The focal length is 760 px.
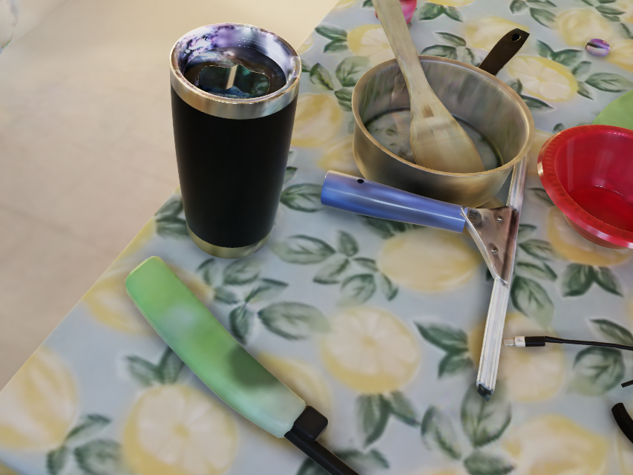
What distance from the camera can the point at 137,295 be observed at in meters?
0.551

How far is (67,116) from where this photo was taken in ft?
5.836

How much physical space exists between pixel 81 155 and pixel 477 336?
1316mm

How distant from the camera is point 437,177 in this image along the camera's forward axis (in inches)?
24.83

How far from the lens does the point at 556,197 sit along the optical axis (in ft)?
2.080

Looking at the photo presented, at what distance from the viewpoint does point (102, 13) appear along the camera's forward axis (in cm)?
206.4

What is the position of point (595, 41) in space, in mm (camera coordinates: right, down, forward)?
(319, -224, 871)

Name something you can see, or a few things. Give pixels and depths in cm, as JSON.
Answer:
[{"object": "red bowl", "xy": [621, 209], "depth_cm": 70.2}, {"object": "green handle", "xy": [216, 363], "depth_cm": 52.2}, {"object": "black tumbler", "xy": [217, 133], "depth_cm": 49.5}, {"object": "light wooden utensil", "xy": [435, 147], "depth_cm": 69.0}]

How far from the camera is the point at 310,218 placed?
2.132 ft

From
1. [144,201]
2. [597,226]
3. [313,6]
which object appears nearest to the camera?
[597,226]

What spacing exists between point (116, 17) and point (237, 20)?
0.328 m

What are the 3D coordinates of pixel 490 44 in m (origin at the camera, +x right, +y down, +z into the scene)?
(0.196, -0.218, 0.857)

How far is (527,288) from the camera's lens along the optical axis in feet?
2.056

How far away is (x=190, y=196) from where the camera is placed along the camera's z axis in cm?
56.1

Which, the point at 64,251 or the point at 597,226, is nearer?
the point at 597,226

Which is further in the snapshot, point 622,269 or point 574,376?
point 622,269

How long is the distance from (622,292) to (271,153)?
326mm

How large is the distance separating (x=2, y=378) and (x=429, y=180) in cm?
98.7
